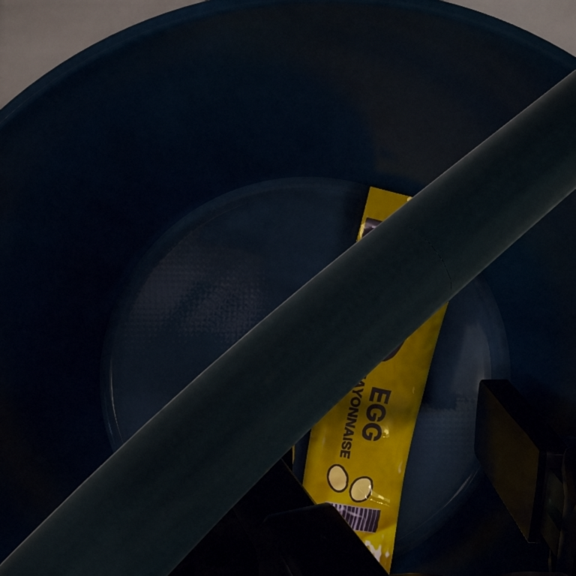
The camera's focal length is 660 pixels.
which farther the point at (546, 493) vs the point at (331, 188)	the point at (331, 188)
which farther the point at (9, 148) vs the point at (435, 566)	the point at (435, 566)
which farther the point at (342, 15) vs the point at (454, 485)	the point at (454, 485)
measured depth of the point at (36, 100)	0.115 m
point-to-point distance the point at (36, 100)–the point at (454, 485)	0.151 m
